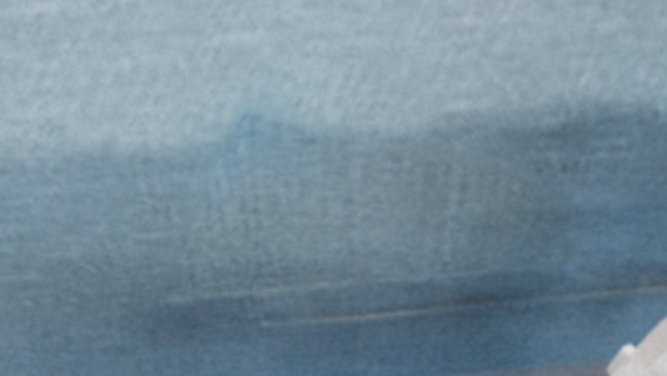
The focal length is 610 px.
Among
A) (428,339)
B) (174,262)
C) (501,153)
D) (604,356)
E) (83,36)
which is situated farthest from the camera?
(604,356)

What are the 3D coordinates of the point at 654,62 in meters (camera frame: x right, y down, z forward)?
(0.143, -0.055, 0.289)

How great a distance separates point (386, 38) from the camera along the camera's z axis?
0.278m

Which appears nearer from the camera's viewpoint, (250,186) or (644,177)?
(250,186)

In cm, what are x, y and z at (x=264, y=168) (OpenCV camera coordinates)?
(-3.2, -0.8, 28.2)

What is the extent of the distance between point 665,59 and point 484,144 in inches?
3.42

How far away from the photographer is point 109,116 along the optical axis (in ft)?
0.863

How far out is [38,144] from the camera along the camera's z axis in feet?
0.857

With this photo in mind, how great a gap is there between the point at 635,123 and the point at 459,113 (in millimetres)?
85

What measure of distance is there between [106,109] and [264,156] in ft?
0.231

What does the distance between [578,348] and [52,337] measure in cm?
36.3

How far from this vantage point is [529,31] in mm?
285

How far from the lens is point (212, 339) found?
37.5cm

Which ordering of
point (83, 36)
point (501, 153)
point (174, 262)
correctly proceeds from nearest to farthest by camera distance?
point (83, 36), point (501, 153), point (174, 262)

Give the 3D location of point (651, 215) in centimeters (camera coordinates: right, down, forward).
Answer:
(17.2, 1.6, 34.0)

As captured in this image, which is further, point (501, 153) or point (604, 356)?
point (604, 356)

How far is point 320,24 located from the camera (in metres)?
0.276

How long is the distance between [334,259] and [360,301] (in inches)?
1.82

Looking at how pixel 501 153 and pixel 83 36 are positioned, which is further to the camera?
pixel 501 153

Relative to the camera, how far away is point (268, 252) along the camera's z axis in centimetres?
32.1

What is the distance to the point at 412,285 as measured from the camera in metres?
0.359

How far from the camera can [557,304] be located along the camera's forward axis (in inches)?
15.54

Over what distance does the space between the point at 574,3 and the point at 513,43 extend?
33 millimetres
